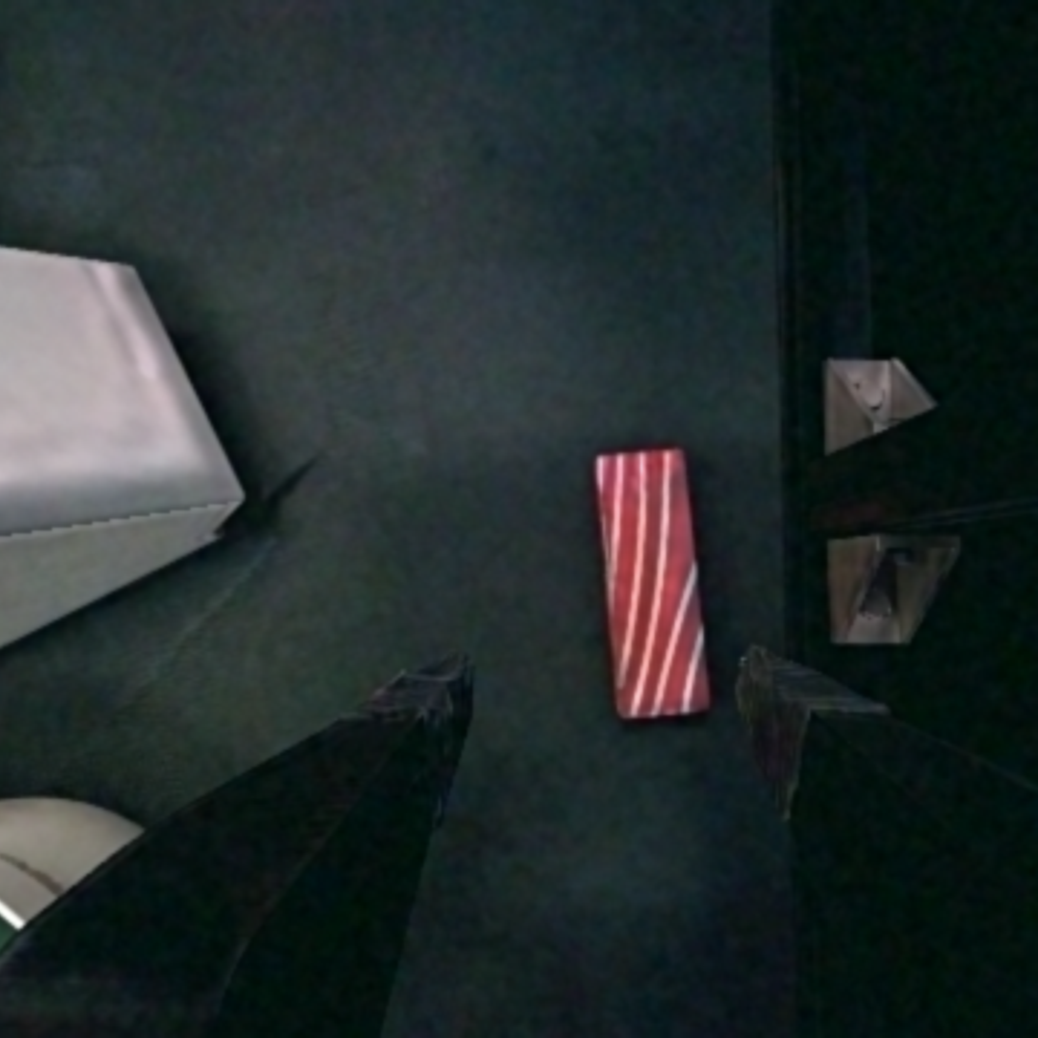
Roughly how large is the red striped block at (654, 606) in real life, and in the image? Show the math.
Physical span ≈ 7.5 cm
Edge pixels: (640, 453), (664, 715)
Apparent span = √((664 − 640)² + (715 − 453)²) = 263 px
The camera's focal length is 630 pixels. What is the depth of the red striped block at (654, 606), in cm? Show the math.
Depth = focal length × physical span / apparent span = 630 × 7.5 / 263 = 18.0 cm
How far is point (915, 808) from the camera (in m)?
0.069
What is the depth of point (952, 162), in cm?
15.2
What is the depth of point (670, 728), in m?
0.189
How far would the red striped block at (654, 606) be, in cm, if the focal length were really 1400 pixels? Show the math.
Depth = focal length × physical span / apparent span = 1400 × 7.5 / 263 = 39.9 cm
